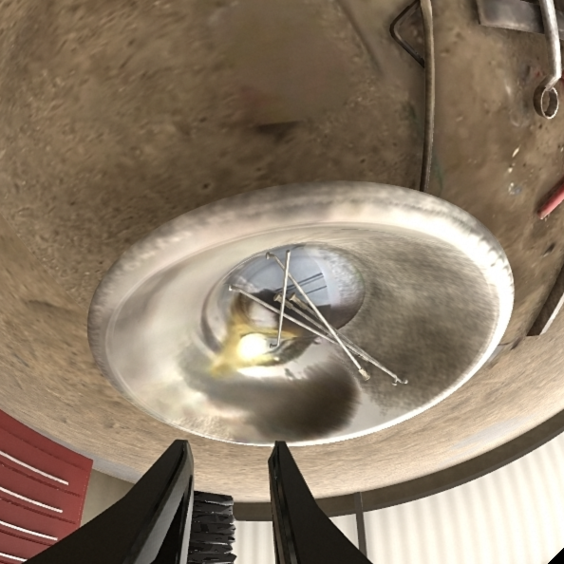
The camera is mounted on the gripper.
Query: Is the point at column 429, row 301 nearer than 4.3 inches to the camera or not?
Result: No
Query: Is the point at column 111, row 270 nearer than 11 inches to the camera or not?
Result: Yes
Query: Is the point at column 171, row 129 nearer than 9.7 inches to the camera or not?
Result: Yes
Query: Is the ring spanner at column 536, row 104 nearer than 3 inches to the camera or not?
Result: No
